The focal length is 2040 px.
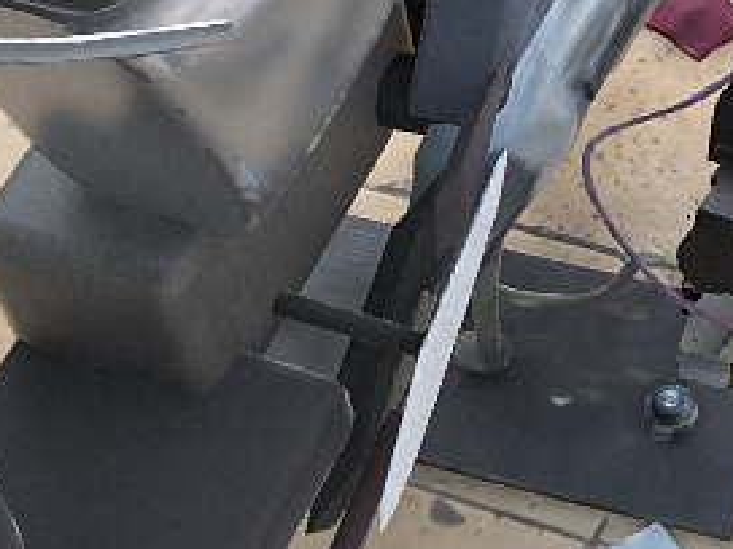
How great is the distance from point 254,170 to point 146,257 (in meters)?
0.128

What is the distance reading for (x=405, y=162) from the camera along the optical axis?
2.024 metres

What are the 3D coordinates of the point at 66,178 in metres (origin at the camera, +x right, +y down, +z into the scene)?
(-0.218, -0.069, 1.479)

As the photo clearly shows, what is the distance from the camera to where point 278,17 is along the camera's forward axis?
128.3cm

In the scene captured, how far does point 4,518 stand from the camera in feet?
3.235

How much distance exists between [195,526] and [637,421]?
19.97 inches

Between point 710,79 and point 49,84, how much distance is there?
91.2cm

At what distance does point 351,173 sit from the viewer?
5.349ft

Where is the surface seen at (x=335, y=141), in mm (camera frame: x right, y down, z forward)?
(-24, -103, 1585)

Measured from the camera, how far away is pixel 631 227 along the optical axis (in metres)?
1.932

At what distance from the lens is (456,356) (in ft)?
6.067

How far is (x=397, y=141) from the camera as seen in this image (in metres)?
2.043

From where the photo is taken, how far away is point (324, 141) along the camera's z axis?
1567 mm
